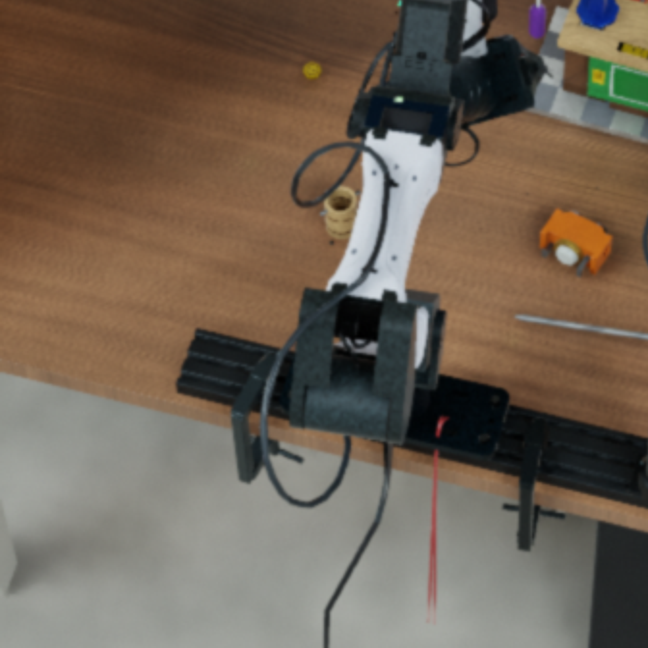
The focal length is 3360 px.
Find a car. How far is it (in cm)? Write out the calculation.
Location: (577, 232)
Endpoints: (545, 225), (605, 259)
Apparent span = √((605 - 545)² + (259 - 225)²) = 69 px
Physical span ≈ 6.5 cm
Distance = focal length × physical span / apparent span = 3360 × 6.5 / 69 = 316.5 cm
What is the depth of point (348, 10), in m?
3.310
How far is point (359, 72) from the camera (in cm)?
327.0
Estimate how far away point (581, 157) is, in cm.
322.6
